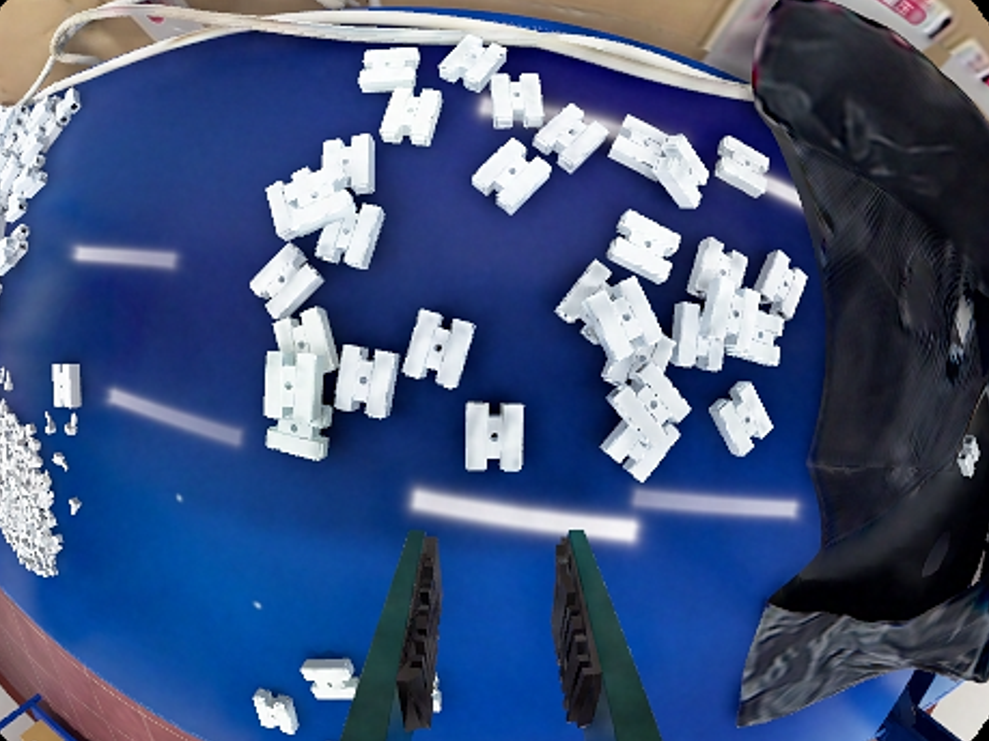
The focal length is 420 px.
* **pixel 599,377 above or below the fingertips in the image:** above
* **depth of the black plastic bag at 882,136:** 10.4 centimetres
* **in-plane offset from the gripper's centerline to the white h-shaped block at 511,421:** 0.5 centimetres to the right, 2.8 centimetres up
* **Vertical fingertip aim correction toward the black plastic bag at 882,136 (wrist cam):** up
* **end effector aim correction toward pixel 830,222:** 14.7 centimetres to the right, 10.2 centimetres up
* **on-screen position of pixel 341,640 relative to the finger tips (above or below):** below
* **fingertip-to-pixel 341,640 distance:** 8.7 centimetres
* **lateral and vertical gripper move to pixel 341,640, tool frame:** 6.0 centimetres to the left, 6.1 centimetres down
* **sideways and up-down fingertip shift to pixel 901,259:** 19.8 centimetres to the right, 9.3 centimetres up
